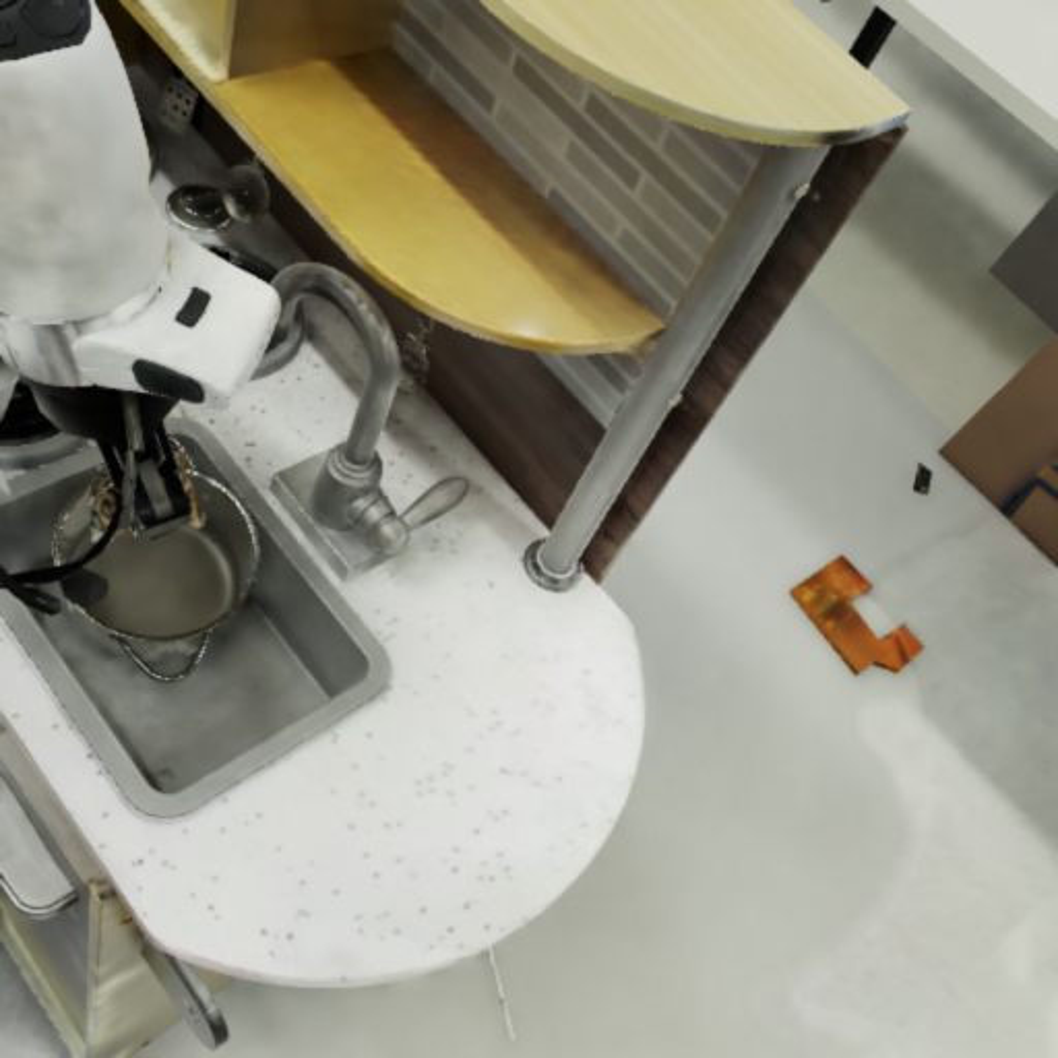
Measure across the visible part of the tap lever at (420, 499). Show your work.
Physical size ≈ 6.9 cm
Opposite edges: (371, 539), (449, 477)
Size in the image = sqrt((449 - 371)^2 + (539 - 477)^2) = 100 px
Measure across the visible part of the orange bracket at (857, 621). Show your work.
Physical size ≈ 17.9 cm
Opposite edges: (817, 572), (898, 672)
Size in the image = sqrt((898 - 817)^2 + (672 - 572)^2) = 129 px
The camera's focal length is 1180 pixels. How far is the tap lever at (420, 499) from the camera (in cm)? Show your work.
Depth = focal length * physical size / size in the image = 1180 * 6.9 / 100 = 81.4 cm
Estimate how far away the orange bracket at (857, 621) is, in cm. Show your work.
Depth = focal length * physical size / size in the image = 1180 * 17.9 / 129 = 163.7 cm
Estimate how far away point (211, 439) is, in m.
0.829
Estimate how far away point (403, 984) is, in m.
1.220
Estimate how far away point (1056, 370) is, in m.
1.738
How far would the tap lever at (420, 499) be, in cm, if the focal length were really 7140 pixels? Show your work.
Depth = focal length * physical size / size in the image = 7140 * 6.9 / 100 = 492.7 cm
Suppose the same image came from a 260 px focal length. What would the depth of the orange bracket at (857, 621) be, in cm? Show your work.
Depth = focal length * physical size / size in the image = 260 * 17.9 / 129 = 36.1 cm
